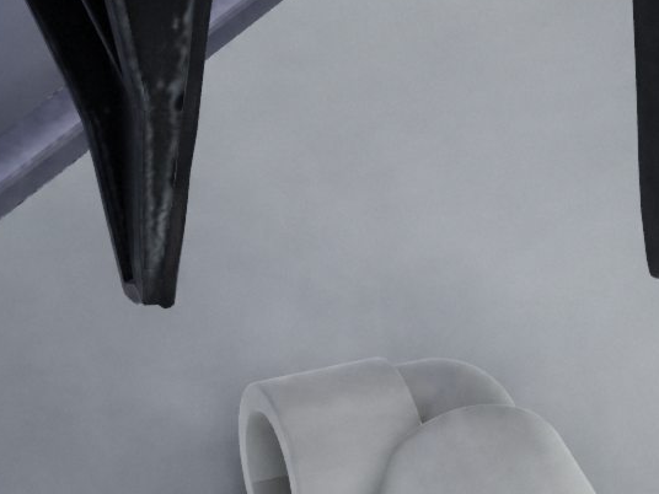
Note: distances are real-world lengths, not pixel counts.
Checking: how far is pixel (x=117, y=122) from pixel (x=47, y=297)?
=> 93 millimeters
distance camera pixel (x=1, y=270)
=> 556 millimeters
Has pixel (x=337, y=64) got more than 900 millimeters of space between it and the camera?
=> No
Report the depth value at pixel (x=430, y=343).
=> 554 millimeters
